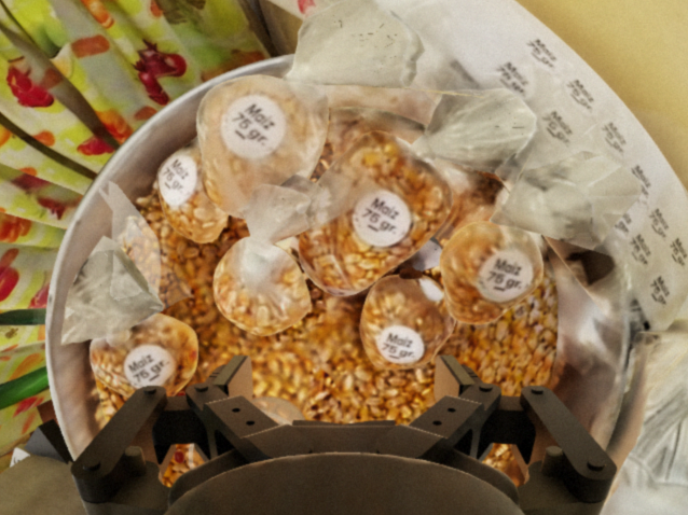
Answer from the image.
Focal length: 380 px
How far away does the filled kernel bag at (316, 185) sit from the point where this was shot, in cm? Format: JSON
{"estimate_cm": 17.9}

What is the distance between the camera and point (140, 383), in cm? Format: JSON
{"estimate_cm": 20.1}

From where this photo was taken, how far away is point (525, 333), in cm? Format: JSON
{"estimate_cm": 27.1}

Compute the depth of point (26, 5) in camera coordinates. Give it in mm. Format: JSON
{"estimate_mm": 212}

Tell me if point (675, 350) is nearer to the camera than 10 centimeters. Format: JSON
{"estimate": false}

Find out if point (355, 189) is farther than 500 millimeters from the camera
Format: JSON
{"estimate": false}

